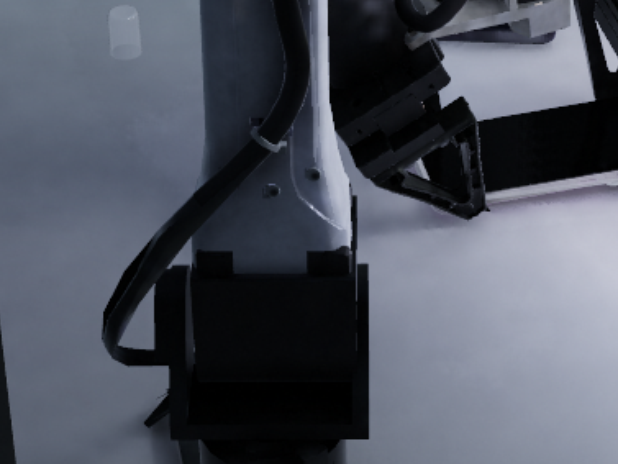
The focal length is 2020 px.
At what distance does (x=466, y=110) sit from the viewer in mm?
1021

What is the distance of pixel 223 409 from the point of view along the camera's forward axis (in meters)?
0.839

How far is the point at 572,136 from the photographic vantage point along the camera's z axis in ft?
3.665

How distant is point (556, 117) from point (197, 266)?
1.277 ft

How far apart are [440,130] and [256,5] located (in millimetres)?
296

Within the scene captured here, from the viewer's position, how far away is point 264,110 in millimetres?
761

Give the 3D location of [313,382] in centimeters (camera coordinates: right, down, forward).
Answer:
(0.2, 6.3, 85.1)

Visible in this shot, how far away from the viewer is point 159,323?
830 mm

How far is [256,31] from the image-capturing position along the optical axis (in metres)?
0.743

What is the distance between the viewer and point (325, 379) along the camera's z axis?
0.834 meters

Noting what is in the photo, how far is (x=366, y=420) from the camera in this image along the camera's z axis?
829 mm

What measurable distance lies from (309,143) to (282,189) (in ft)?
0.073

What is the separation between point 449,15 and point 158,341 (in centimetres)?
26.6

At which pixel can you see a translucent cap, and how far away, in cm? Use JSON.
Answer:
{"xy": [128, 23], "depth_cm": 121.1}

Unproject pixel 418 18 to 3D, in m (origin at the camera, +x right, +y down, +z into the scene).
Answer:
(0.055, -0.107, 1.006)
